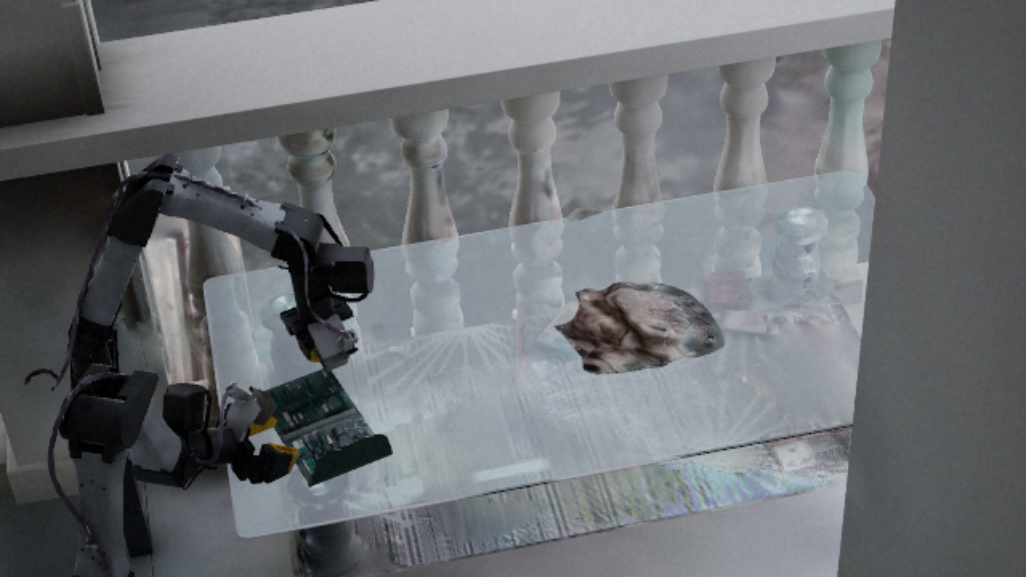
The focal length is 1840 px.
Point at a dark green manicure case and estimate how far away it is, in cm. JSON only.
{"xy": [351, 446], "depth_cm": 279.2}
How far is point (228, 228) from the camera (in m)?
2.774
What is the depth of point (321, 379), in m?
3.010
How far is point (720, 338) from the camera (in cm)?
301.6
